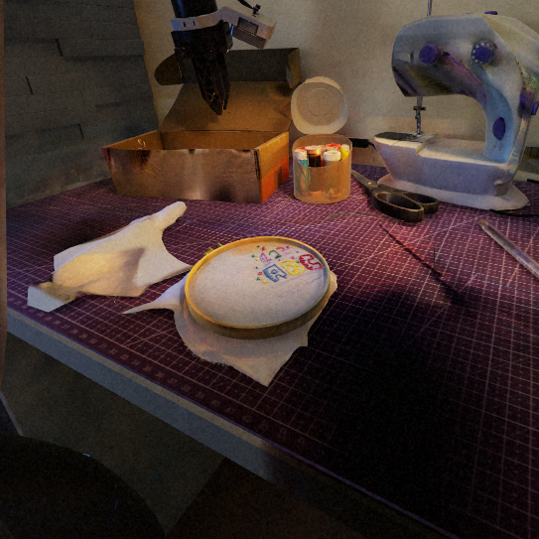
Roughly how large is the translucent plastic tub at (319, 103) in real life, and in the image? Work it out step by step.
Physical span: about 15.0 cm
Edge pixels: (320, 76), (323, 203)
Span in pixels = sqrt((323 - 320)^2 + (203 - 76)^2) = 127 px
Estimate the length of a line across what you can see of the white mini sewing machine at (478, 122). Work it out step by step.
Physical span: about 18.5 cm
Edge pixels: (461, 205), (501, 16)
Span in pixels = sqrt((501 - 461)^2 + (205 - 16)^2) = 193 px
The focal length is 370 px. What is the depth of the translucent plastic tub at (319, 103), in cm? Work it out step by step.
Distance = focal length * physical span / span in pixels = 370 * 15.0 / 127 = 43.7 cm
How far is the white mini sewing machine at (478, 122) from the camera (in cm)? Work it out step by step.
Distance = focal length * physical span / span in pixels = 370 * 18.5 / 193 = 35.5 cm
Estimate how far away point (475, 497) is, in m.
0.146
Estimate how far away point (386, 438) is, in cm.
17.0
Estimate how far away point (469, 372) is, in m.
0.203
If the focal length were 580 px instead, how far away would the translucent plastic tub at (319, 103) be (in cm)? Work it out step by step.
Distance = focal length * physical span / span in pixels = 580 * 15.0 / 127 = 68.5 cm
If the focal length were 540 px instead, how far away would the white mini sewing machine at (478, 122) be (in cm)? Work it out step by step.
Distance = focal length * physical span / span in pixels = 540 * 18.5 / 193 = 51.8 cm
